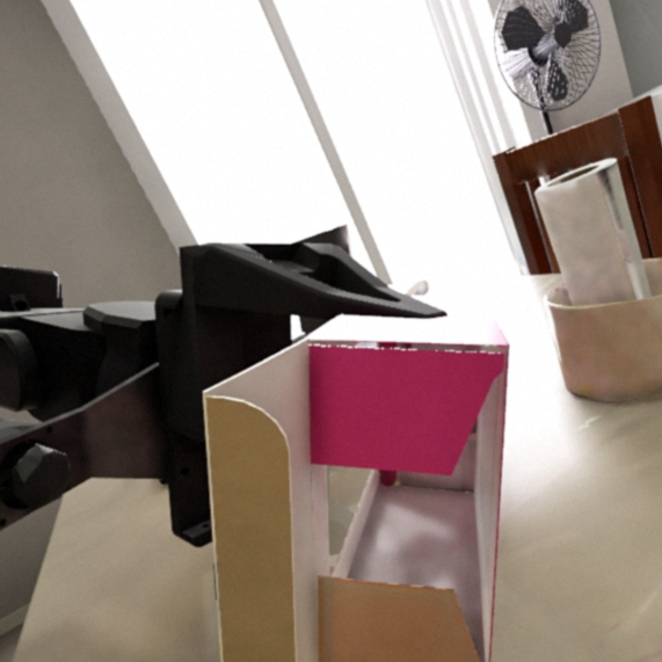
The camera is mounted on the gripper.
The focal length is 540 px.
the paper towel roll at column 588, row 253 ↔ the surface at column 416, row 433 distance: 0.432 meters
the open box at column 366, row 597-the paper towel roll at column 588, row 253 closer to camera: the open box
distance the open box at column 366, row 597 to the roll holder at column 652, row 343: 0.431 meters
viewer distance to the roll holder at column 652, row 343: 0.462 meters
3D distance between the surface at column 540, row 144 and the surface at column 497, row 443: 1.116 meters
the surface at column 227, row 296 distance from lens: 0.179 meters
